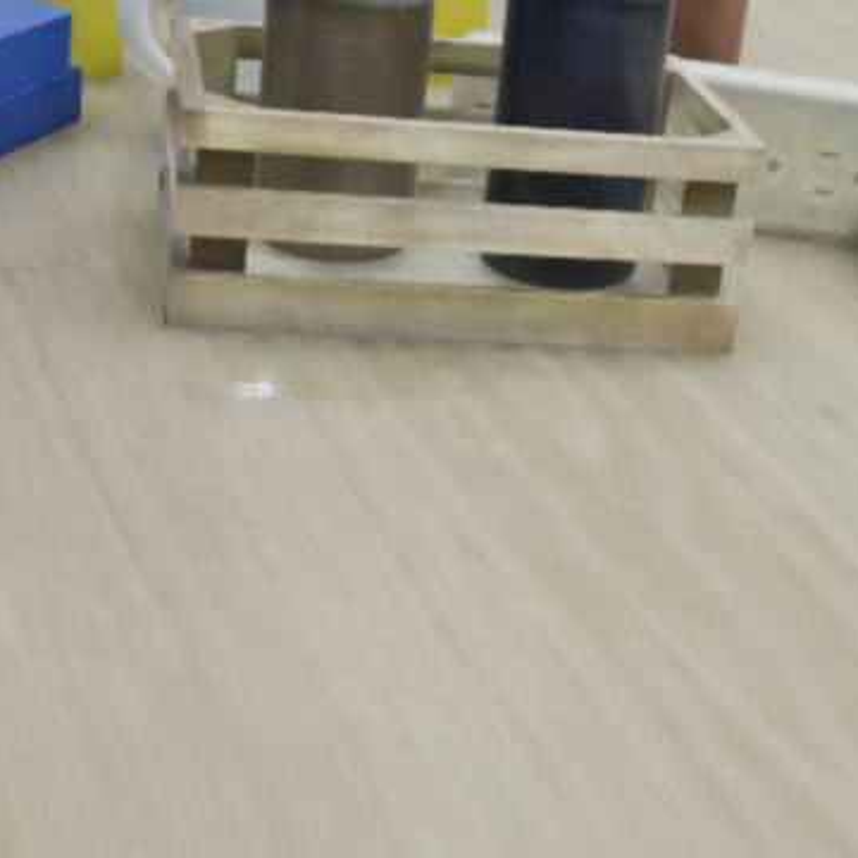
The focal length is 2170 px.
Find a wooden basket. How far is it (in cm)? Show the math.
Location: (225, 218)
Edge pixels: (160, 171), (748, 216)
Span in pixels = √((748 - 160)² + (216 - 171)²) = 590 px
Actual span ≈ 16.2 cm
Distance = focal length · actual span / span in pixels = 2170 · 16.2 / 590 = 59.6 cm
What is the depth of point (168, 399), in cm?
53.5
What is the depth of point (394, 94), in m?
0.62
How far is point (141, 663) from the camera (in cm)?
41.0
